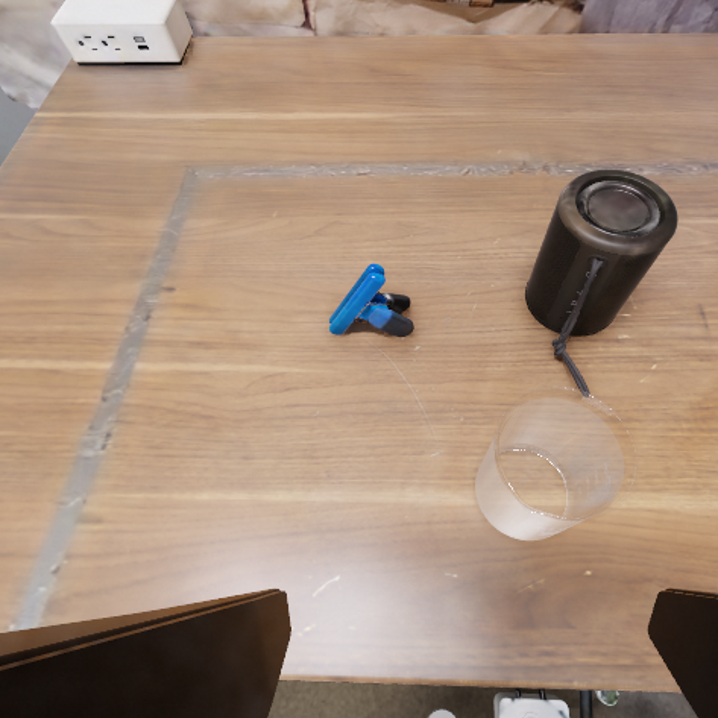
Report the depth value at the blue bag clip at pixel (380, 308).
roughly 13.6 inches
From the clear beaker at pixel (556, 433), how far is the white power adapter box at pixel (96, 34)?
roughly 28.1 inches
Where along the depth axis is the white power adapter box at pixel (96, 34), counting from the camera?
roughly 23.9 inches
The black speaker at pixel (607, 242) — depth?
roughly 10.5 inches
